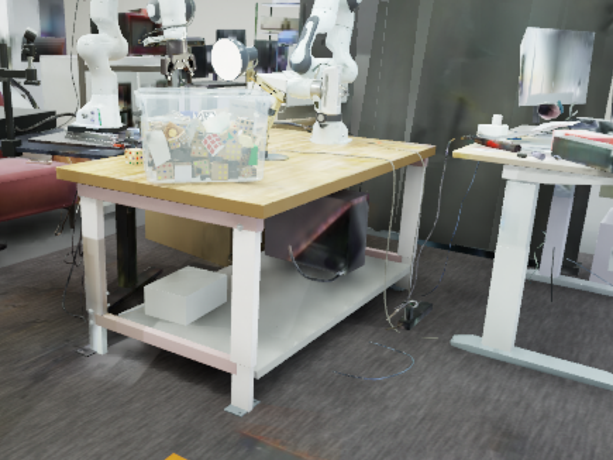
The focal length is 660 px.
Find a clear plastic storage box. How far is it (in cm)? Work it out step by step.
Position in the image: (175, 150)
Opposite edges: (142, 135), (265, 135)
Size in pixels = 265 - 142 = 123 px
Physical size ≈ 40.9 cm
Depth = focal length × physical size / size in pixels = 660 × 40.9 / 123 = 219.5 cm
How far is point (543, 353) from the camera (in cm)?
270.4
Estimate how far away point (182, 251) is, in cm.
387.0
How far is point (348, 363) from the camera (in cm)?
258.2
